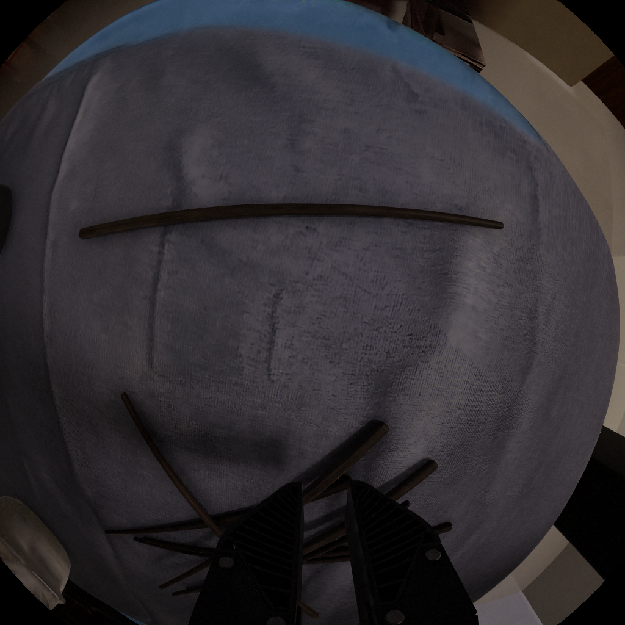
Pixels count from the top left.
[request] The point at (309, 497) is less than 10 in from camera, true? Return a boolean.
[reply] true
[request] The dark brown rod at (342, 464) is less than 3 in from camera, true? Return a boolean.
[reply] false
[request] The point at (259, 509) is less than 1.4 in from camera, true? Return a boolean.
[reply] false
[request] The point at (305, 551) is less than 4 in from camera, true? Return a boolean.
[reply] false
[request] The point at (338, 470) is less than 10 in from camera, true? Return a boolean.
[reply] true
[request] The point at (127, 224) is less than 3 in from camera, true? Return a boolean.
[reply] false
